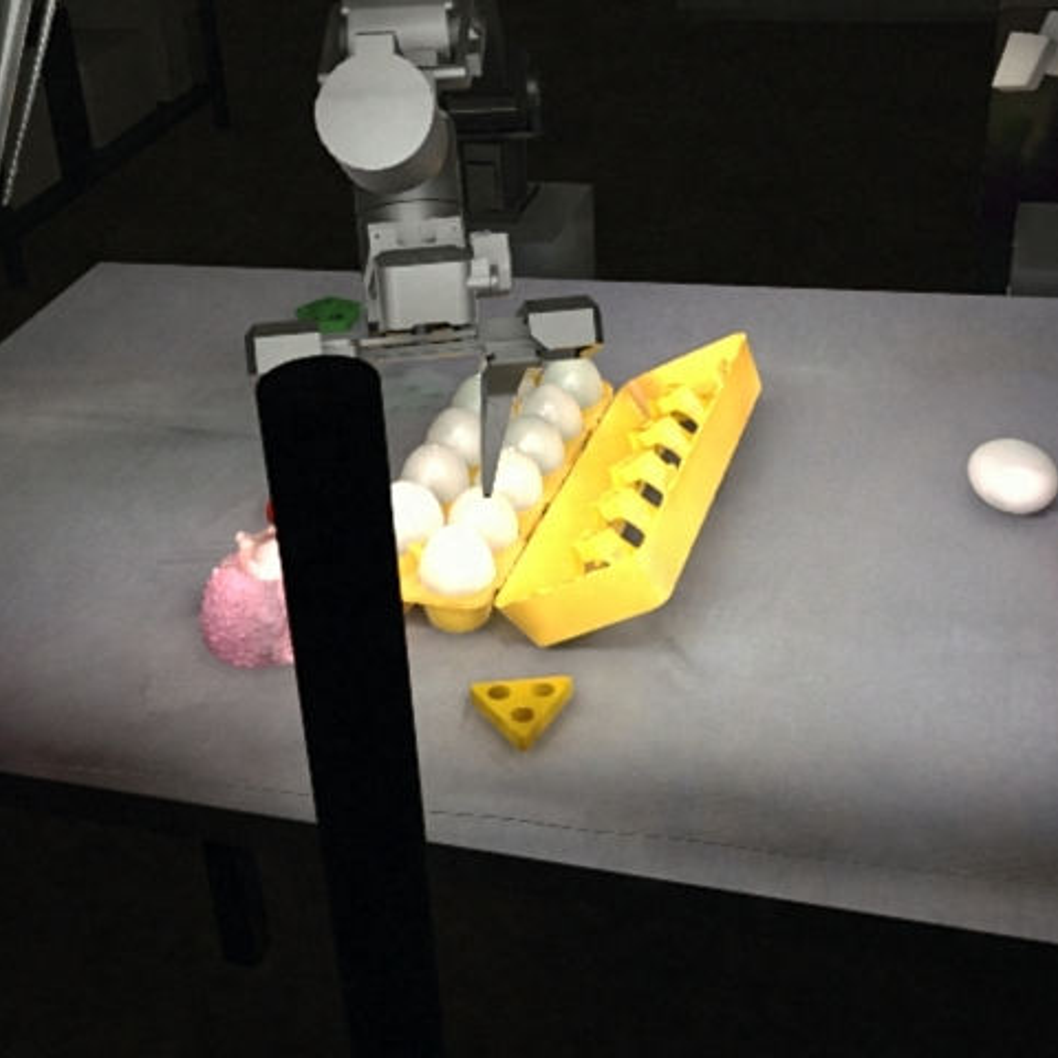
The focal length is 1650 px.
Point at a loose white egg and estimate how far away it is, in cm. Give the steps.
Pixel: (1001, 474)
Endpoints: (1012, 439), (1012, 510)
Span in pixels = 510 - 439 = 71 px
Real span: about 4.1 cm
Depth = focal length * real span / span in pixels = 1650 * 4.1 / 71 = 95.3 cm
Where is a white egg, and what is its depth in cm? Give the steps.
Pixel: (444, 558)
Endpoints: (420, 559), (493, 559)
Span in pixels = 493 - 420 = 73 px
Real span: about 3.9 cm
Depth = focal length * real span / span in pixels = 1650 * 3.9 / 73 = 88.2 cm
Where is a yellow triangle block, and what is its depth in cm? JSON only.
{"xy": [532, 713], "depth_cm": 82.1}
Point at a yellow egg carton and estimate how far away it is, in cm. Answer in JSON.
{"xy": [589, 596], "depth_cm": 84.1}
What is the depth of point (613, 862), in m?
0.738
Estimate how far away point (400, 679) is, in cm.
34.1
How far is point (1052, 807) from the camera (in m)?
0.746
